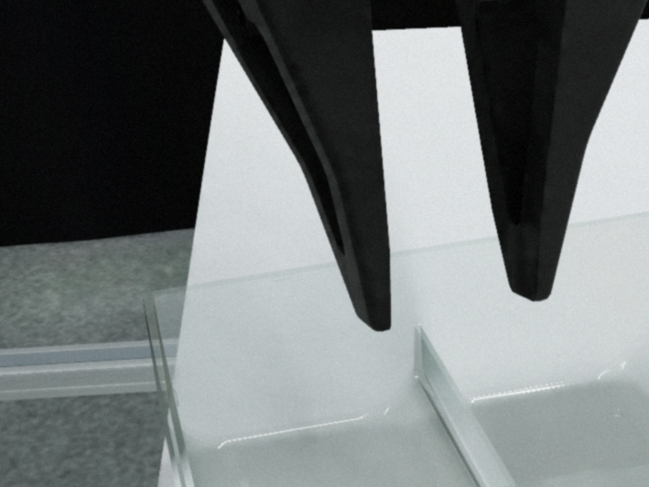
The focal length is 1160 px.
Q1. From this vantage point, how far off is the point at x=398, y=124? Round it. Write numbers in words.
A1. forty-four centimetres

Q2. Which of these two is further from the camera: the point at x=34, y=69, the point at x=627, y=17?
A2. the point at x=34, y=69

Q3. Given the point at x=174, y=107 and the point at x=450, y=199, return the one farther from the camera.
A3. the point at x=174, y=107

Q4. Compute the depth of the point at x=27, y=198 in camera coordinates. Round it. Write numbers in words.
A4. one hundred sixty-seven centimetres

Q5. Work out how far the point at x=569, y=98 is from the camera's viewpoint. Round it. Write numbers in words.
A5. twenty-one centimetres

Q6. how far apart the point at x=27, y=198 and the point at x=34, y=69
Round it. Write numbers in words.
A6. twenty centimetres

